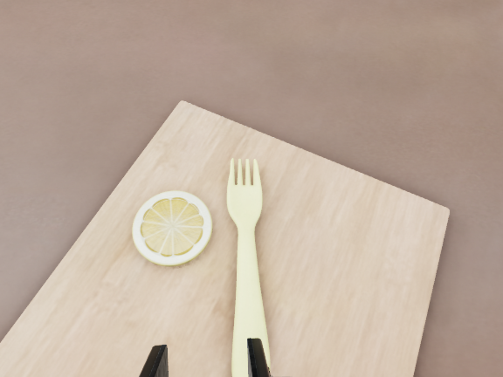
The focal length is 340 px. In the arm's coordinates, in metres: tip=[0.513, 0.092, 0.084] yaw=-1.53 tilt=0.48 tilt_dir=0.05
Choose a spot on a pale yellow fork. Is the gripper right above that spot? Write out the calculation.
Pale yellow fork: pixel (254, 324)
Where the gripper would land: (215, 361)
Offset right in the image: about 0.025 m
Offset up in the image: about 0.020 m
Image right, in the arm's axes = (cos(yaw), sin(yaw)) = (cos(-1.53), sin(-1.53)) = (0.041, -0.999)
Image up, in the arm's axes = (-sin(yaw), cos(yaw)) = (0.999, 0.041)
Move = offset right * image right + offset up * image up = 0.025 * (0.041, -0.999) + 0.020 * (0.999, 0.041) = (0.021, -0.024) m
New position = tip + move = (0.513, 0.092) + (0.021, -0.024) = (0.534, 0.068) m
Distance to move = sqrt(0.021^2 + (-0.024)^2) = 0.032 m
Lined up (within 0.02 m)? 0.032 >= 0.02, so no
